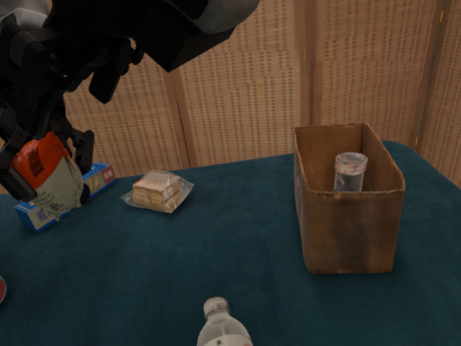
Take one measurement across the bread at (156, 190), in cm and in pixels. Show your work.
Actual size ≈ 8.6 cm
Edge pixels: (153, 209), (160, 170)
Size in the image = sqrt((160 - 153)^2 + (209 - 170)^2) = 40 px
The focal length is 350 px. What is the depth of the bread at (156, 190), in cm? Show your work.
Distance = focal length * actual size / size in the image = 350 * 8.6 / 40 = 75.2 cm
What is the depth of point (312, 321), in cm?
45.4
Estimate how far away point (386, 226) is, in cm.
46.2
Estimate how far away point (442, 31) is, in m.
1.169
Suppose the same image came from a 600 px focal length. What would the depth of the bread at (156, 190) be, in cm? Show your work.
Distance = focal length * actual size / size in the image = 600 * 8.6 / 40 = 129.0 cm
